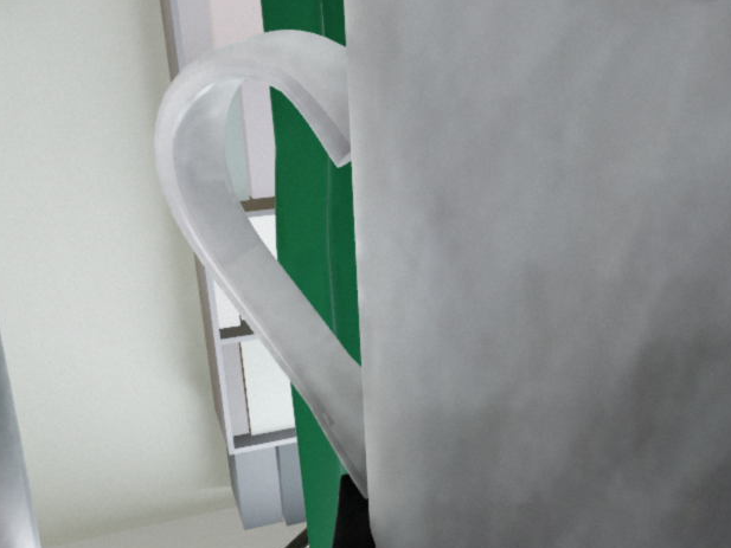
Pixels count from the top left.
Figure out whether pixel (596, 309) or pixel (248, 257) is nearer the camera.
pixel (596, 309)
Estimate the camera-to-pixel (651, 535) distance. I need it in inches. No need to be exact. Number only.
3
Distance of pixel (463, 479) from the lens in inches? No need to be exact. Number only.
4
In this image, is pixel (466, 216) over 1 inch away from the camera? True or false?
True.
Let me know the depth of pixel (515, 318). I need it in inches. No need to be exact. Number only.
3
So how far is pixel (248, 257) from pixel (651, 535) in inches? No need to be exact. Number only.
3
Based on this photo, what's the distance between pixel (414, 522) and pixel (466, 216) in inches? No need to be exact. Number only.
2
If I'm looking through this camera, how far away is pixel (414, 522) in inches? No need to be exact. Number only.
4
